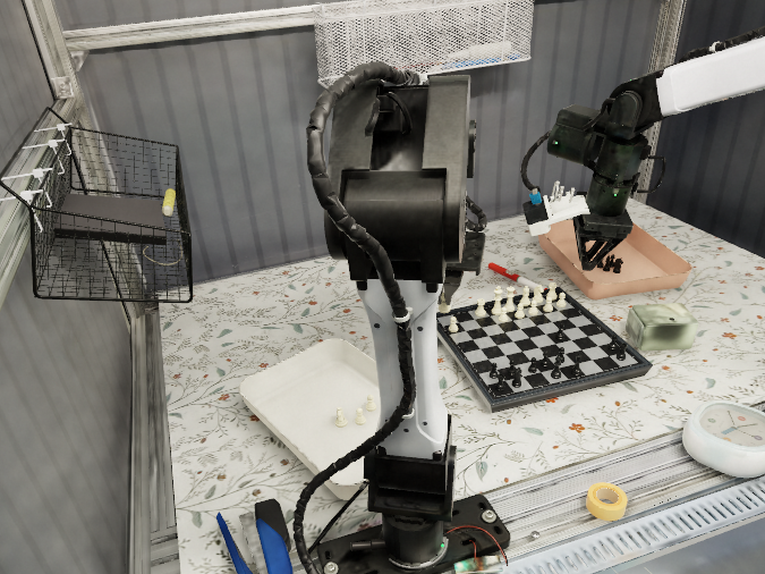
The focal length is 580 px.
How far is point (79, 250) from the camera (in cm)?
84.5
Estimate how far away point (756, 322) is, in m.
0.924
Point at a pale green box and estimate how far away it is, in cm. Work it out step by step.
Pixel: (649, 320)
Opposite edges: (662, 304), (662, 350)
Span in pixels = 350 - 304 = 46 px
Real span ≈ 7.4 cm
Distance from the camera = focal length · real span / span in pixels = 580 · 7.4 / 46 = 93.3 cm
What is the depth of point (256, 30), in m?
1.002
